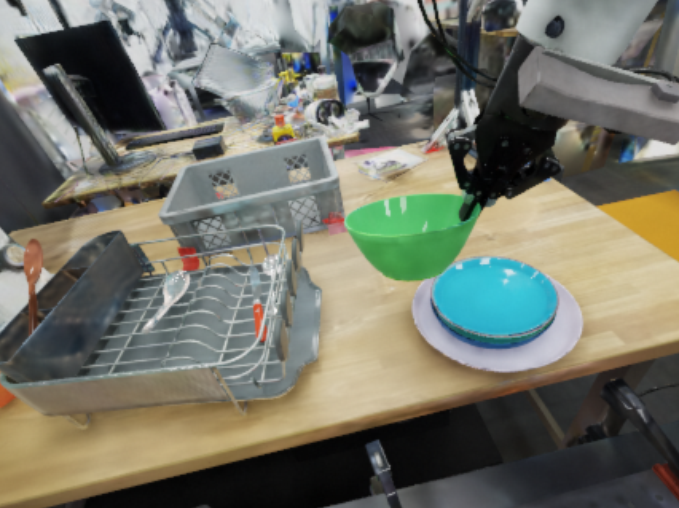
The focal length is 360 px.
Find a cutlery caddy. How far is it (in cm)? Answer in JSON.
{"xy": [61, 344], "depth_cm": 50.1}
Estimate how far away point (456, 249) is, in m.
0.390
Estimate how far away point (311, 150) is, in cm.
97.8
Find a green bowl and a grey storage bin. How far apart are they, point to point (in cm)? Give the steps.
Green bowl: pixel (402, 222), depth ≈ 49.3 cm
Grey storage bin: pixel (317, 199), depth ≈ 79.3 cm
Gap across the image ≈ 18.6 cm
Depth gap = 79.3 − 49.3 = 30.0 cm
Straight-line distance = √(gap across the image² + depth gap²) = √(18.6² + 30.0²) = 35.3 cm
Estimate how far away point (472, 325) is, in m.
0.522
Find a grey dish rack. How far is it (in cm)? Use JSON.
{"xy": [206, 355], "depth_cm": 55.8}
